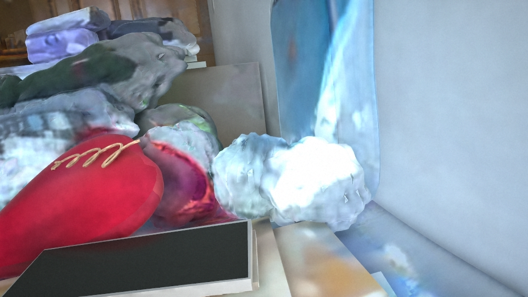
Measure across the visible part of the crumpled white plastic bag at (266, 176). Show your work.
Real size ≈ 16.1 cm
Opposite edges: (208, 169), (369, 190)
Apparent size = √((369 - 208)² + (190 - 169)²) = 162 px
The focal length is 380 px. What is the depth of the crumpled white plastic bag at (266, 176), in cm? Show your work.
Depth = focal length × real size / apparent size = 380 × 16.1 / 162 = 37.8 cm
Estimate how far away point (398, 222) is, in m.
0.369
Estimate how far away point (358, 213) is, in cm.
34.3
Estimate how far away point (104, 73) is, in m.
0.435
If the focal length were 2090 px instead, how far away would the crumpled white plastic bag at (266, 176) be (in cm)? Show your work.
Depth = focal length × real size / apparent size = 2090 × 16.1 / 162 = 207.7 cm
